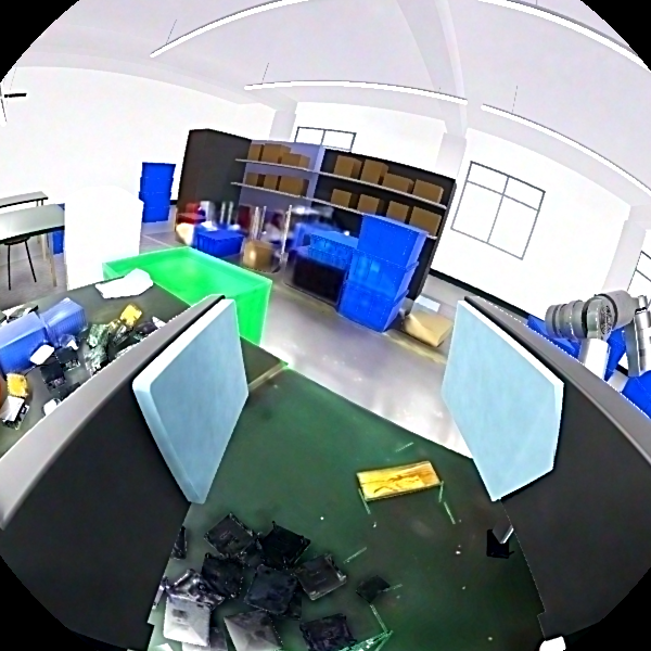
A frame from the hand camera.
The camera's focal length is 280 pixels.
<question>What is the depth value of the dark square slab @ (276, 592)?
(a) 102 cm
(b) 17 cm
(c) 30 cm
(d) 56 cm</question>
<answer>b</answer>
<question>How far is pixel (174, 588) from where the picture was taken?
(a) 32 cm
(b) 15 cm</question>
<answer>b</answer>
<question>Need to know if pixel (562, 355) is further from the camera than pixel (208, 263).
(a) No
(b) Yes</question>
<answer>a</answer>
<question>Pixel (381, 449) is how far from the camera?
(a) 80 cm
(b) 18 cm
(c) 9 cm
(d) 38 cm</question>
<answer>d</answer>
<question>Find the distance between pixel (357, 537) and the camera.
(a) 7 cm
(b) 13 cm
(c) 25 cm</question>
<answer>c</answer>
<question>Find the distance between pixel (349, 490) and the camera.
(a) 134 cm
(b) 31 cm
(c) 64 cm
(d) 278 cm</question>
<answer>b</answer>
<question>What's the 3D distance pixel (569, 448) to the dark square slab @ (276, 592)?
(a) 27 cm
(b) 39 cm</question>
<answer>a</answer>
